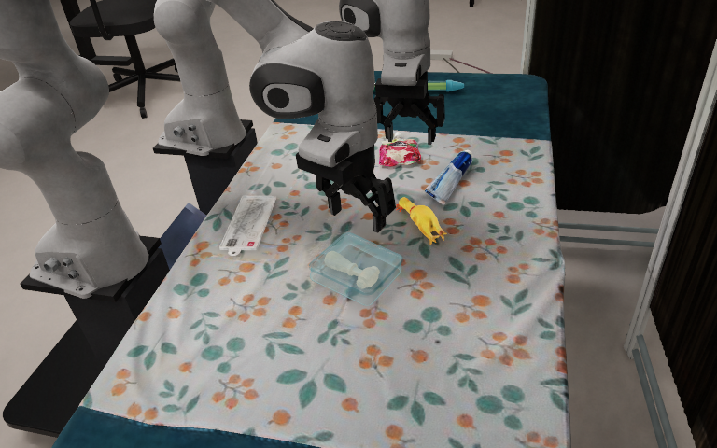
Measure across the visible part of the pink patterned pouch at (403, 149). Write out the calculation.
True size ≈ 9.2 cm
Opposite edges: (379, 152), (418, 148)
Size in pixels = √((418 - 379)² + (152 - 148)²) = 39 px
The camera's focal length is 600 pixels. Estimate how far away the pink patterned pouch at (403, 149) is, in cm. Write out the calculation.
Distance from the camera = focal length × true size / size in pixels = 600 × 9.2 / 39 = 141.5 cm
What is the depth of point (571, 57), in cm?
172.4
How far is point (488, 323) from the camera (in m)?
0.983
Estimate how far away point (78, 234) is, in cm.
105.2
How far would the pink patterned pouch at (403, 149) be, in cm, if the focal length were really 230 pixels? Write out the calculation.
Distance from the camera = focal length × true size / size in pixels = 230 × 9.2 / 39 = 54.3 cm
